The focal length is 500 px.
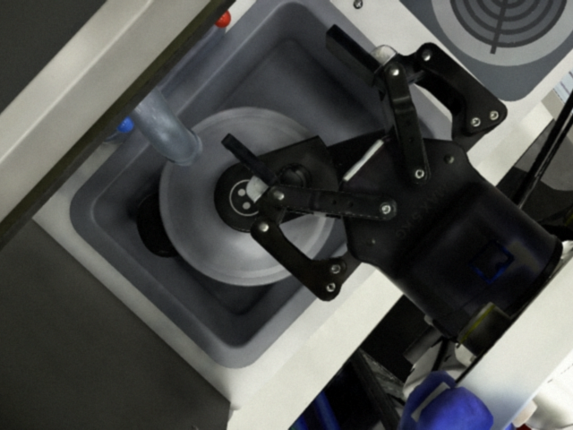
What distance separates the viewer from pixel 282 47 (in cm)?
44.3

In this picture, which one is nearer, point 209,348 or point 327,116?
point 209,348

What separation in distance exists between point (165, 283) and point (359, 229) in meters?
0.181

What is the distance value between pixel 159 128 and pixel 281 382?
787 mm

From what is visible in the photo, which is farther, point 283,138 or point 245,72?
point 245,72

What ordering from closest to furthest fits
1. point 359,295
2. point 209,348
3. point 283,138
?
point 283,138 → point 209,348 → point 359,295

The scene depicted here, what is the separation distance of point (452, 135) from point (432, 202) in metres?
0.048

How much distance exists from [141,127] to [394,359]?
69.77 inches

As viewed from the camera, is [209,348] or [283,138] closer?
[283,138]

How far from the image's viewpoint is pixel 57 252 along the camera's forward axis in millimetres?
359

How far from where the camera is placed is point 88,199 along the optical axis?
1.216 feet

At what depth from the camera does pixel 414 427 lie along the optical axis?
178mm

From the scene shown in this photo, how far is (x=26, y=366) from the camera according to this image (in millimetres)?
230

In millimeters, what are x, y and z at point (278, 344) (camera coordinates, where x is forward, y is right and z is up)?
(385, -6, -100)

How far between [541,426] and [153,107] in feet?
0.782

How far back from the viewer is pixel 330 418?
4.337ft

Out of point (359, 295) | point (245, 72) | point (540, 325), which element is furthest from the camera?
point (359, 295)

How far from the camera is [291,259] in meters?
0.267

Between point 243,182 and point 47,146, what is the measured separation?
200 millimetres

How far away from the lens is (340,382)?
1819 millimetres

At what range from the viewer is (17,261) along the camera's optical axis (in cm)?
30.2

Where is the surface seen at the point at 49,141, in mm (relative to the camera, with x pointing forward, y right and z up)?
(146, -71, 22)

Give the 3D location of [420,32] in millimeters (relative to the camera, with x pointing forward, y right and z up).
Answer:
(378, 100, 137)
